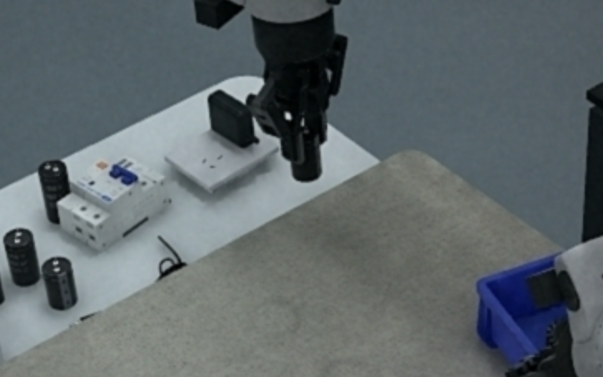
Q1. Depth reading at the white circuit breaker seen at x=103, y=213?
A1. 1.72 m

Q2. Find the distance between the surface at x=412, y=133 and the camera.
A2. 3.04 m

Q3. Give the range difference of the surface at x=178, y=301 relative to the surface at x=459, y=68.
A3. -1.59 m

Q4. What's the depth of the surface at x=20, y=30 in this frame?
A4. 3.38 m

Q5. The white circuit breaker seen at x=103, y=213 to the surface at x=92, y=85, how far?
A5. 1.53 m

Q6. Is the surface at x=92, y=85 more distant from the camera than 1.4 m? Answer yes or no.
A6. Yes

